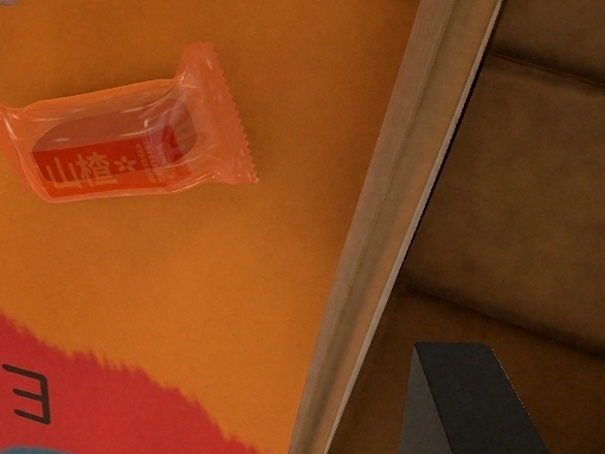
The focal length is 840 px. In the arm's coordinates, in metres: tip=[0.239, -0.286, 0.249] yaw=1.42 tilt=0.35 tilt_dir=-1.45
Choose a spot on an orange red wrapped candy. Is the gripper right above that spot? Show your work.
Orange red wrapped candy: pixel (154, 154)
Where the gripper would land: (422, 2)
Error right in the picture ≈ -0.060 m
Error up in the picture ≈ -0.039 m
Picture right, in the arm's axes = (cos(yaw), sin(yaw)) = (cos(1.42), sin(1.42)) = (0.150, 0.989)
Picture up, in the arm's axes = (-sin(yaw), cos(yaw)) = (-0.989, 0.150)
Move = error right × picture right + error up × picture up = -0.060 × (0.150, 0.989) + (-0.039) × (-0.989, 0.150) = (0.030, -0.065) m
Target = tip + move = (0.239, -0.286) + (0.030, -0.065) = (0.269, -0.351) m
Distance to move = √(0.030² + (-0.065)²) = 0.072 m
Lined up (within 0.02 m)? 0.072 ≥ 0.02, so no
